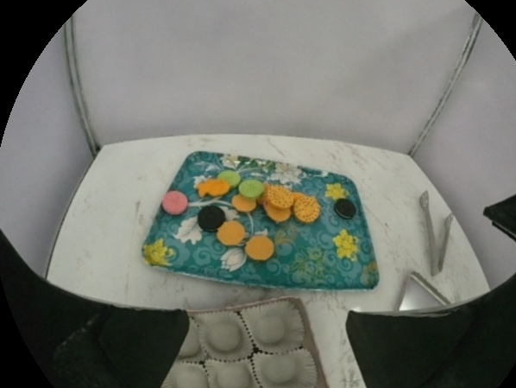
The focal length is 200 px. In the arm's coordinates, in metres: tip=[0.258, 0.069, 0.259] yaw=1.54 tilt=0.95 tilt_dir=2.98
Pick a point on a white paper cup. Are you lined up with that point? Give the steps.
White paper cup: pixel (303, 375)
Where the gripper would land if it went straight down: (246, 331)
Error right in the picture ≈ 0.072 m
Error up in the picture ≈ -0.061 m
Picture right, in the arm's axes = (cos(yaw), sin(yaw)) = (cos(1.54), sin(1.54)) = (0.031, 1.000)
Picture up, in the arm's axes = (-sin(yaw), cos(yaw)) = (-1.000, 0.031)
Move = error right × picture right + error up × picture up = 0.072 × (0.031, 1.000) + (-0.061) × (-1.000, 0.031) = (0.063, 0.070) m
New position = tip + move = (0.258, 0.069) + (0.063, 0.070) = (0.321, 0.139) m
Length of the move = √(0.063² + 0.070²) = 0.094 m
Lined up (within 0.02 m)? 0.094 ≥ 0.02, so no
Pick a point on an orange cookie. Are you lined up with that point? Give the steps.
Orange cookie: pixel (264, 251)
Where the gripper would land if it went straight down: (246, 331)
Error right in the picture ≈ 0.020 m
Error up in the picture ≈ 0.114 m
Picture right, in the arm's axes = (cos(yaw), sin(yaw)) = (cos(1.54), sin(1.54)) = (0.031, 1.000)
Picture up, in the arm's axes = (-sin(yaw), cos(yaw)) = (-1.000, 0.031)
Move = error right × picture right + error up × picture up = 0.020 × (0.031, 1.000) + 0.114 × (-1.000, 0.031) = (-0.113, 0.024) m
New position = tip + move = (0.258, 0.069) + (-0.113, 0.024) = (0.145, 0.093) m
Length of the move = √((-0.113)² + 0.024²) = 0.116 m
Lined up (within 0.02 m)? 0.116 ≥ 0.02, so no
